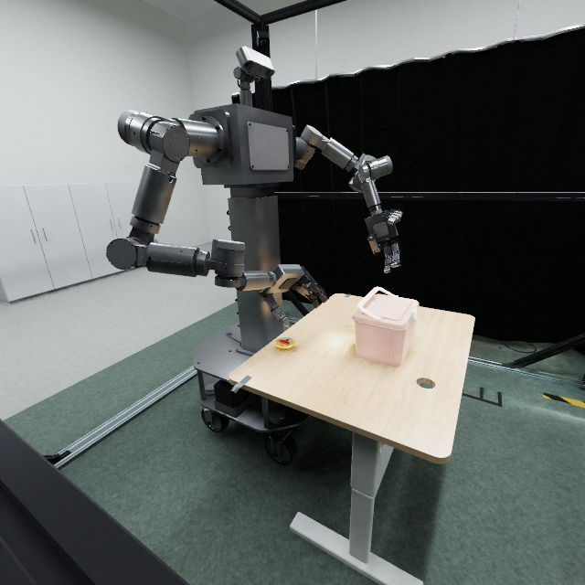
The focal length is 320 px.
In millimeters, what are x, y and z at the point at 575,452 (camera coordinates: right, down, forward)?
(1172, 664, 1326)

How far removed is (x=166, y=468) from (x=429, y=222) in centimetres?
199.8

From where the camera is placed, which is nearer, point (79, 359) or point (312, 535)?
point (312, 535)

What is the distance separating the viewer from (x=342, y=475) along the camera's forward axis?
1.258 metres

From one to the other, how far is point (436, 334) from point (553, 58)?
1.494 meters

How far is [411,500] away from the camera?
1.156m

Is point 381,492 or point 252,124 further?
point 381,492

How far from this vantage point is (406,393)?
0.838 m

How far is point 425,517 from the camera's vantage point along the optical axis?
1.096 m

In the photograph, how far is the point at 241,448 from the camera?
1400mm

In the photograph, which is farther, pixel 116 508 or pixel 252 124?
pixel 116 508

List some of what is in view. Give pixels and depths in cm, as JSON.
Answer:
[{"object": "pink storage box", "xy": [392, 329], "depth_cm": 90.9}]

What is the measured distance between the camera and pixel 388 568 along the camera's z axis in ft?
3.067

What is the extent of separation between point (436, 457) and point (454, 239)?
1761 mm

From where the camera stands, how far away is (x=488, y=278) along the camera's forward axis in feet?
6.849

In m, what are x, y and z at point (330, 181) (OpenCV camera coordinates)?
(0.278, -0.814, 2.346)

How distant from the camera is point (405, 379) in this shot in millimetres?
893

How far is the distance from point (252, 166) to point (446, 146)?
1395 mm
